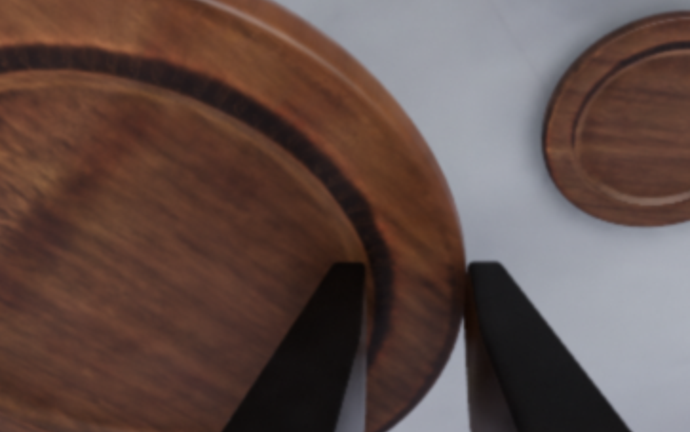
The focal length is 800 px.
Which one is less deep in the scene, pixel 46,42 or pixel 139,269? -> pixel 46,42
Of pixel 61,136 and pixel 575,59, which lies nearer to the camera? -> pixel 61,136
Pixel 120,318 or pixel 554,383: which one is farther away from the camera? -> pixel 120,318
